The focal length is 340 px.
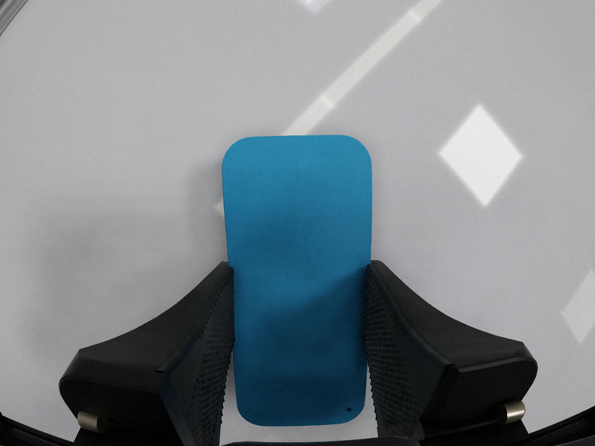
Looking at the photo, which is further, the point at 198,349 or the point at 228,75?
the point at 228,75

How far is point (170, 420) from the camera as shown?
49 millimetres

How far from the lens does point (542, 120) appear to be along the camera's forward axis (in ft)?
0.46

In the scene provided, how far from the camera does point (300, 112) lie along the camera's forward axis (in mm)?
138

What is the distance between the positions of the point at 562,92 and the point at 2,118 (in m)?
0.32

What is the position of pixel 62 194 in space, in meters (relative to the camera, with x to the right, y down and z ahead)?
(-0.115, -0.013, 0.138)

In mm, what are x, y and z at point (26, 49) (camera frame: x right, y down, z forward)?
(-154, -97, 130)

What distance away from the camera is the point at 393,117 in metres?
0.14

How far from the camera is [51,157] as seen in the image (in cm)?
13.6

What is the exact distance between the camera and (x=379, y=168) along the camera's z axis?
0.14 meters

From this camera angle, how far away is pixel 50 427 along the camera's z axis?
0.492 feet

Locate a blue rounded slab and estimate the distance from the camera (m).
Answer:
[315,224], 0.108 m

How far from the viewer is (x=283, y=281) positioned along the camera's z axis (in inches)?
4.34

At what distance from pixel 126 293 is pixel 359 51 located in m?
0.15

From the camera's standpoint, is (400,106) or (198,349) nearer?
(198,349)

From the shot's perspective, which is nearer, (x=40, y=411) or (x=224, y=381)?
(x=224, y=381)

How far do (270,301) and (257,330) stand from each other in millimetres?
12

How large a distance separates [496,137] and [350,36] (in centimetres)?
8.4
